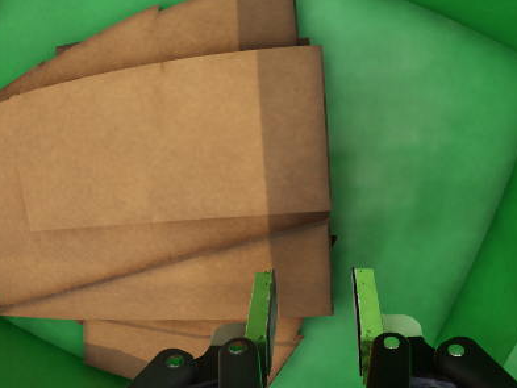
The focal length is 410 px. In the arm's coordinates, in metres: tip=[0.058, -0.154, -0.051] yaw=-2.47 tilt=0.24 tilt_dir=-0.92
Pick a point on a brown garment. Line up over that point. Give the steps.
Brown garment: at (136, 212)
Spot straight below the gripper: (315, 265)
Offset right in the image ≈ -0.080 m
Offset up in the image ≈ 0.031 m
Image right, in the arm's axes = (cos(yaw), sin(yaw)) = (cos(-2.47), sin(-2.47)) = (-0.783, -0.622)
Image up, in the arm's axes = (-sin(yaw), cos(yaw)) = (0.622, -0.783)
Move = offset right × image right + offset up × image up = -0.080 × (-0.783, -0.622) + 0.031 × (0.622, -0.783) = (0.082, 0.025) m
Target = tip + move = (0.058, -0.154) + (0.082, 0.025) = (0.140, -0.129) m
Length of the move = √(0.082² + 0.025²) = 0.086 m
Lined up before moving (within 0.02 m)? 0.086 ≥ 0.02, so no
